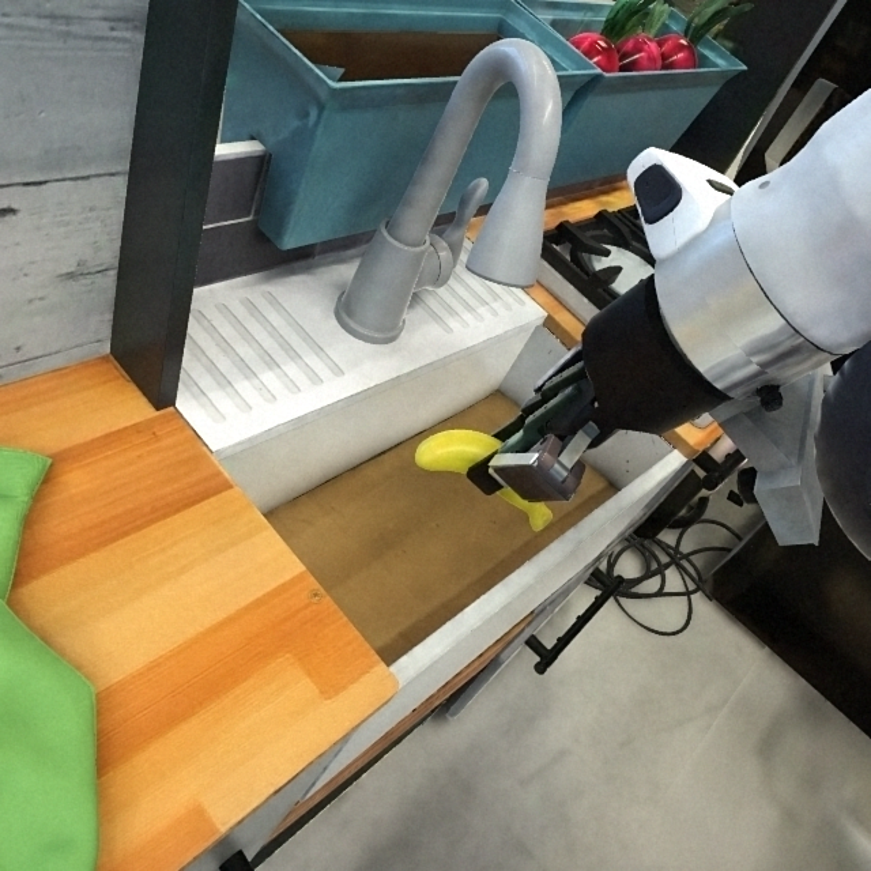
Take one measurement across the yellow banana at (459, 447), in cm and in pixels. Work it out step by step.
Real span ≈ 2.7 cm
Opposite edges: (459, 430), (459, 472)
Apparent span = 472 − 430 = 42 px
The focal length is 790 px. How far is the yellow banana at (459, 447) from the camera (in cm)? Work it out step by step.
Depth = focal length × real span / apparent span = 790 × 2.7 / 42 = 50.8 cm
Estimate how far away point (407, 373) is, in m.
0.54
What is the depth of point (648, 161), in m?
0.39
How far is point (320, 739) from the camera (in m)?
0.35
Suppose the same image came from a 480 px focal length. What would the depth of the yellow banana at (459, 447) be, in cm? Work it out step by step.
Depth = focal length × real span / apparent span = 480 × 2.7 / 42 = 30.9 cm
